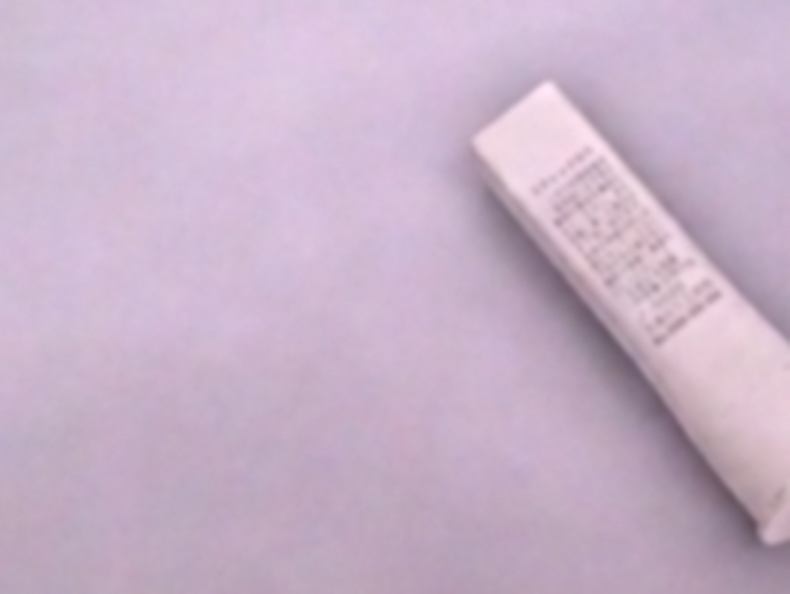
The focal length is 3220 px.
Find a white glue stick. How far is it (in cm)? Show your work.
Location: (618, 270)
Opposite edges: (568, 279), (658, 204)
Size in pixels = sqrt((658 - 568)**2 + (279 - 204)**2) = 117 px
True size ~ 2.1 cm
Distance = focal length * true size / size in pixels = 3220 * 2.1 / 117 = 57.8 cm
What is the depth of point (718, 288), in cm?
55.5
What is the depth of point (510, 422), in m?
0.574
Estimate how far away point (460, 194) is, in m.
0.592
